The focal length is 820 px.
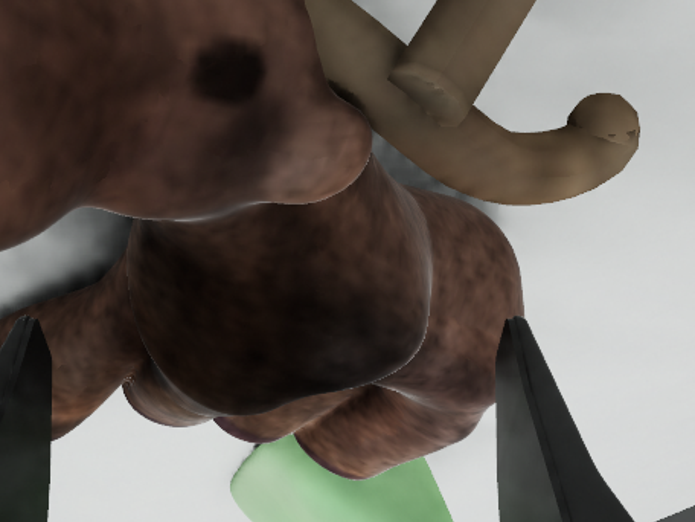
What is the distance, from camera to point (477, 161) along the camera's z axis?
0.12 metres

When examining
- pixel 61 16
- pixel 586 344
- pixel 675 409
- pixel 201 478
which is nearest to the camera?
pixel 61 16

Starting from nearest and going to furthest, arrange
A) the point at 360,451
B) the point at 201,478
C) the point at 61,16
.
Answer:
the point at 61,16
the point at 360,451
the point at 201,478

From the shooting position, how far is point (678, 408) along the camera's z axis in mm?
405

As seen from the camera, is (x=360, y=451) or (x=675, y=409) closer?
(x=360, y=451)

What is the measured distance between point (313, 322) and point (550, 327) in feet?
0.59

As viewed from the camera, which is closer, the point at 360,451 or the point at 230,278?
the point at 230,278

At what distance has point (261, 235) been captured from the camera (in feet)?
0.43

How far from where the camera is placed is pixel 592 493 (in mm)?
109

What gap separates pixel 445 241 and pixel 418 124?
0.08 m

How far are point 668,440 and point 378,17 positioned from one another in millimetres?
354

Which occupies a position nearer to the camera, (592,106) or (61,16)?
(61,16)

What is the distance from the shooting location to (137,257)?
161mm

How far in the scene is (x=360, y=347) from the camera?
5.83 inches

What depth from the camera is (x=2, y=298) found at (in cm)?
22.3

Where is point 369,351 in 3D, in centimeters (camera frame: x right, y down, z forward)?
(0.4, 1.6, 14.9)

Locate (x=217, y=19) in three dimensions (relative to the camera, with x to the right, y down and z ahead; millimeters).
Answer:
(-16, -30, 101)

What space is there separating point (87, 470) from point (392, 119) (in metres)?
0.27

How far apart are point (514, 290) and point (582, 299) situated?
9.8cm

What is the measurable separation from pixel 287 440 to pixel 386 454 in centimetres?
8.8

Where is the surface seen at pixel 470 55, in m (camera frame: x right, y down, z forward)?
(0.016, -0.026, 0.106)

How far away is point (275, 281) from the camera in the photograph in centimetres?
14.0

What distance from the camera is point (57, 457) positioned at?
0.32 metres
